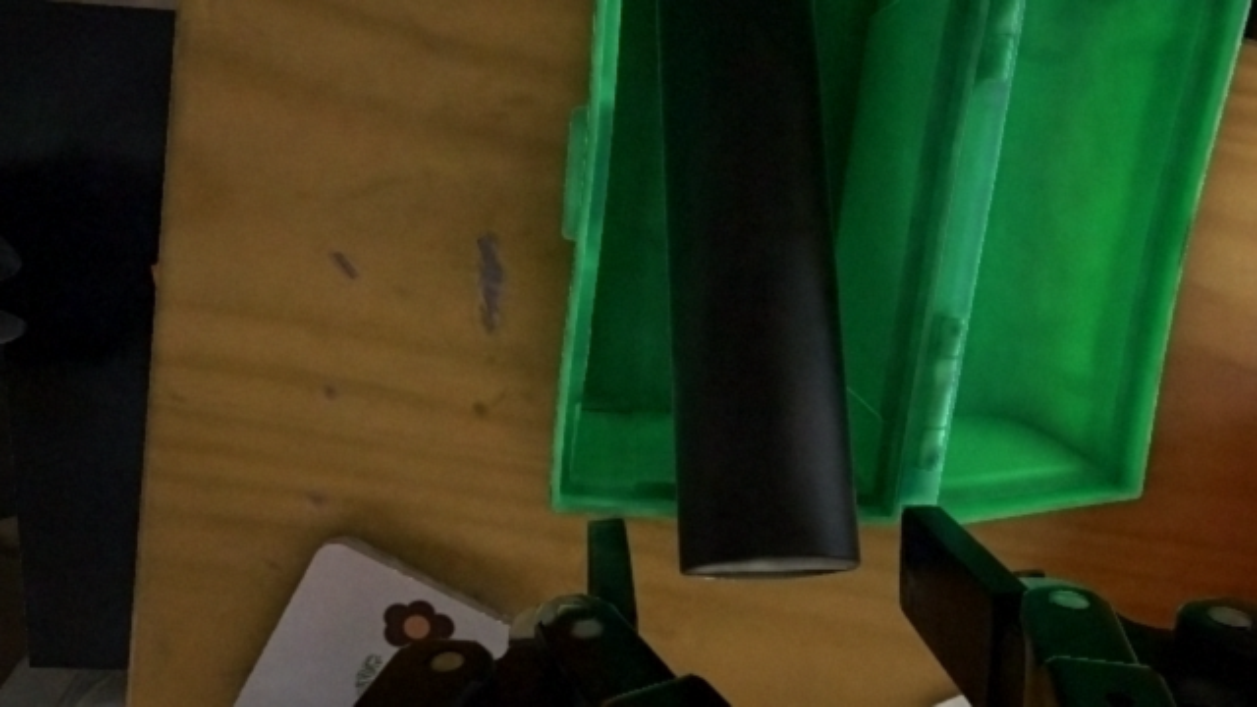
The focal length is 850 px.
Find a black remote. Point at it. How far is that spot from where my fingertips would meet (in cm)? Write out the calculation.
Where the fingertips would meet: pixel (757, 553), depth ≈ 16.7 cm
Black remote: pixel (780, 303), depth ≈ 17.7 cm
Ahead = object depth − fingertip depth = 17.7 − 16.7 = 1.0 cm
Right of the fingertips ≈ 0.6 cm
Down from the fingertips ≈ -5.0 cm
Distance = √(ahead² + right² + down²) = √(1.0² + 0.6² + (-5.0)²) = 5.1 cm
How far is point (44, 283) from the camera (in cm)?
74.5
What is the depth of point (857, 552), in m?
0.176
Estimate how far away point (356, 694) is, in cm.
23.7
